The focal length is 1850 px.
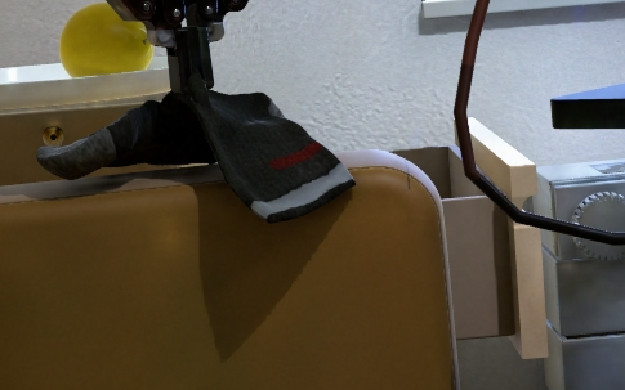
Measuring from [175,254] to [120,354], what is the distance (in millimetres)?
69

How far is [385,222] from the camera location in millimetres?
1084

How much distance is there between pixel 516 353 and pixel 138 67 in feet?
1.89

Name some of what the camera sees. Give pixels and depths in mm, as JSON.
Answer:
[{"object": "dark grey sock", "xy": [192, 129], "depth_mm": 1129}, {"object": "white plate", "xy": [10, 90], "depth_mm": 1294}]

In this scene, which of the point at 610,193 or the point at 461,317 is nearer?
the point at 461,317

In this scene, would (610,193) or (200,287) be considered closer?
(200,287)

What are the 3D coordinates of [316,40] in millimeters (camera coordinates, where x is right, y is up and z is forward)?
(4, 146, 1748)

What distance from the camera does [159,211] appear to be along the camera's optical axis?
108.1cm

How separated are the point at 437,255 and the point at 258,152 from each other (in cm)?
12.3

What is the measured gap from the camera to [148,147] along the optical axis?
3.731 feet

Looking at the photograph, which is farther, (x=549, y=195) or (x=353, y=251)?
(x=549, y=195)

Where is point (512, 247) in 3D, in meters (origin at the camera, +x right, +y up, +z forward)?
(0.140, -0.037, 1.297)

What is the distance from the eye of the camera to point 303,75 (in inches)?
68.97

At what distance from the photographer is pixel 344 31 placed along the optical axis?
5.735ft

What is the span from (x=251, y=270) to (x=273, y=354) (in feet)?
0.17

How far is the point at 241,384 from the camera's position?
3.594 feet

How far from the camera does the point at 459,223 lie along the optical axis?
1.30 meters

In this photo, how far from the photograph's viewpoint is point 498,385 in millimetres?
1792
